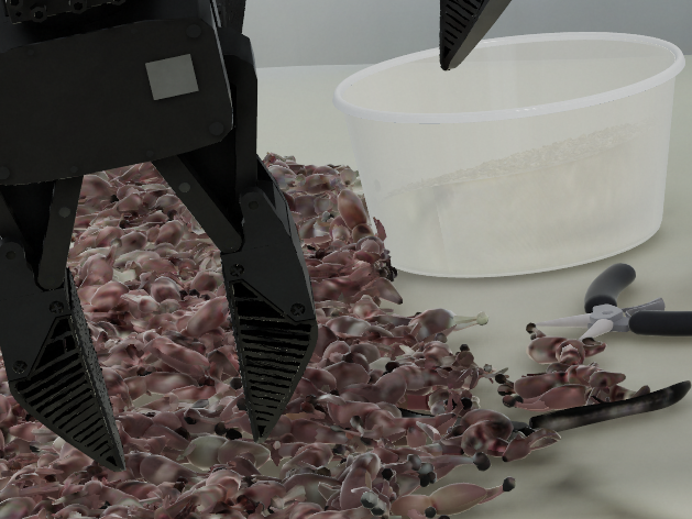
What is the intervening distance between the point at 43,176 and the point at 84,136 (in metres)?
0.02

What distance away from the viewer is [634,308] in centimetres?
215.0

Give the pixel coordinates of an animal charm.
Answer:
(539, 344)

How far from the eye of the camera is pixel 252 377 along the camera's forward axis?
69.18 inches

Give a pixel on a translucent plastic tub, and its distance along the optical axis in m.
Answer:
[504,191], 2.225 m

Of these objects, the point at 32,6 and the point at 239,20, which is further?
the point at 239,20

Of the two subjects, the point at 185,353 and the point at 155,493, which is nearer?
the point at 155,493

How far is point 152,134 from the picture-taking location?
1.69m

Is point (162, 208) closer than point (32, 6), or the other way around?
point (32, 6)

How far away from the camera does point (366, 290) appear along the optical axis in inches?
86.93

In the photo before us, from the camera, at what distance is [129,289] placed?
2220mm

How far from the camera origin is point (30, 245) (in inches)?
68.05

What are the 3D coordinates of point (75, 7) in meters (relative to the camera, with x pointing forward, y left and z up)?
(1.646, 0.080, 0.075)

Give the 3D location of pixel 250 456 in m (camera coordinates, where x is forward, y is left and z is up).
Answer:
(1.994, 0.034, -0.071)

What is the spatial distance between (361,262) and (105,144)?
0.53 metres

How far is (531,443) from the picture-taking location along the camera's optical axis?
1986 mm

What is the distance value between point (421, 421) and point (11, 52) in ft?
1.25

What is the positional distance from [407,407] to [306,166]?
1.251 ft

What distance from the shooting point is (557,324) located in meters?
2.15

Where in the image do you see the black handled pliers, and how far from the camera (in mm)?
(649, 320), 2124 mm
